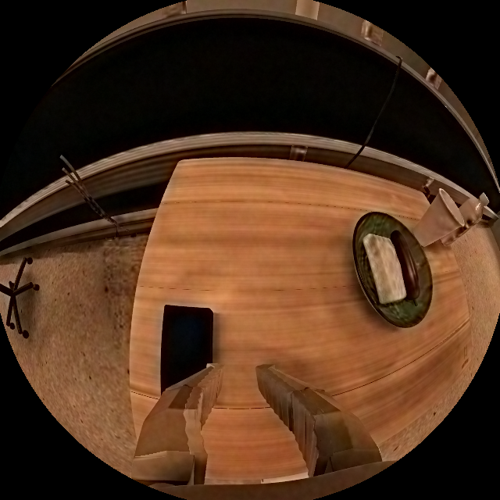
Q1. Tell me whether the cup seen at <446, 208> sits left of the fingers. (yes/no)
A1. No.

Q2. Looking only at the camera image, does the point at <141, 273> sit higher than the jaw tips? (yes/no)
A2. Yes.

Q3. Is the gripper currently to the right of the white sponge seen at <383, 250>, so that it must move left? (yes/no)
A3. No.

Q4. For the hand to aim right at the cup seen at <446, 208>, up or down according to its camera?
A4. up

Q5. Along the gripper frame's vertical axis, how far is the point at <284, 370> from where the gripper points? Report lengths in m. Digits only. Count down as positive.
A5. 0.044

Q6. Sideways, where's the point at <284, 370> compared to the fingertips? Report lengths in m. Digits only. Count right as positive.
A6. 0.048

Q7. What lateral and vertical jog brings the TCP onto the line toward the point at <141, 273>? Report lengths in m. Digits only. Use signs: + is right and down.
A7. (-0.159, -0.077)

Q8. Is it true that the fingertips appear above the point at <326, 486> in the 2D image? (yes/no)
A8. Yes.

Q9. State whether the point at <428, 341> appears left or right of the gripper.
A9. right

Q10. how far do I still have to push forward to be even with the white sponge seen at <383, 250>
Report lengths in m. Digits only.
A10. 0.090

